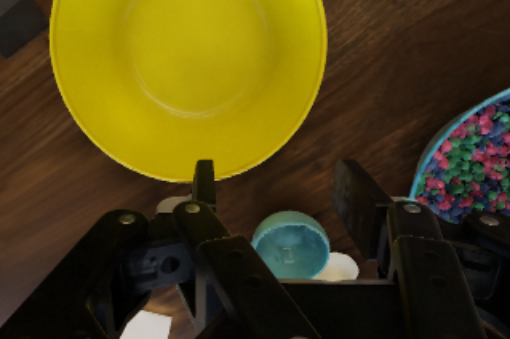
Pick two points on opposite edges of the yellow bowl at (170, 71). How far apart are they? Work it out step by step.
Real size ≈ 17.6 cm
Opposite edges: (49, 37), (327, 37)
Size in the image = 327 - 49 = 278 px
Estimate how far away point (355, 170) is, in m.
0.148
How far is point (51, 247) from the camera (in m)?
0.391
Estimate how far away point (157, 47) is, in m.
0.322
